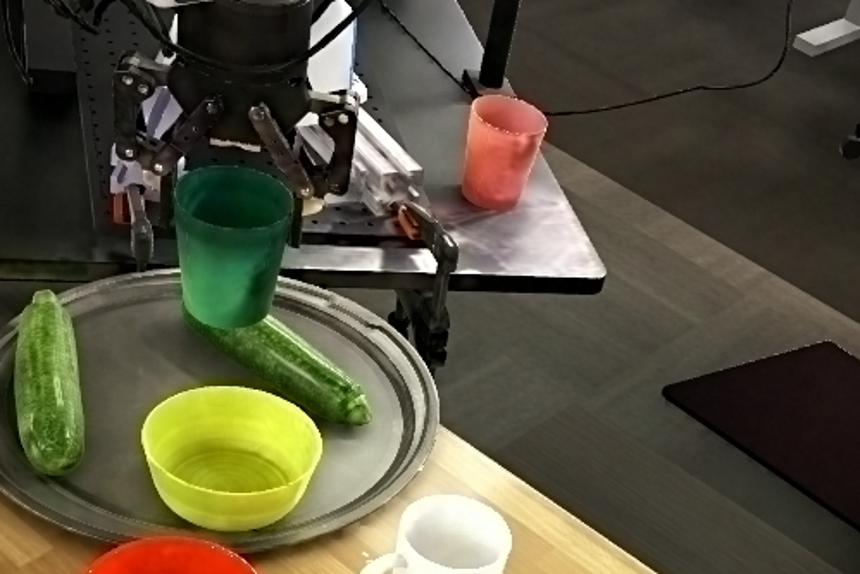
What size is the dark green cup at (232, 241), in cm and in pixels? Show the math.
Physical span ≈ 10.5 cm
Opposite edges: (232, 165), (232, 329)
Span in the image = 329 - 165 = 164 px
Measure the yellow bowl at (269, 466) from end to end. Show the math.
Physical span ≈ 11.6 cm
Opposite edges: (146, 458), (318, 458)
Span in the image = 318 - 146 = 172 px
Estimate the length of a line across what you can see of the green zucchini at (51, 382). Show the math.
Physical span ≈ 4.3 cm
Opposite edges: (14, 387), (79, 379)
Span in the image = sqrt((79 - 14)^2 + (387 - 379)^2) = 65 px
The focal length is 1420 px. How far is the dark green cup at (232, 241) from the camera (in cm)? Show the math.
Depth = focal length * physical span / span in the image = 1420 * 10.5 / 164 = 90.9 cm
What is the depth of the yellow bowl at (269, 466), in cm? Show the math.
Depth = focal length * physical span / span in the image = 1420 * 11.6 / 172 = 95.8 cm
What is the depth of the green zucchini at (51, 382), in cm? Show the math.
Depth = focal length * physical span / span in the image = 1420 * 4.3 / 65 = 93.9 cm
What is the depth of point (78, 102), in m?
1.360
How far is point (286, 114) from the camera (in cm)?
84.6
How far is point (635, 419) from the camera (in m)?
2.505
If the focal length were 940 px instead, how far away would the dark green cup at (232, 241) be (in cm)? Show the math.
Depth = focal length * physical span / span in the image = 940 * 10.5 / 164 = 60.2 cm
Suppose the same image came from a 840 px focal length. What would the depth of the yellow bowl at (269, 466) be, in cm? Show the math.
Depth = focal length * physical span / span in the image = 840 * 11.6 / 172 = 56.7 cm
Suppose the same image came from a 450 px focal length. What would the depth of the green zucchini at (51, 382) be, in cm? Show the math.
Depth = focal length * physical span / span in the image = 450 * 4.3 / 65 = 29.8 cm
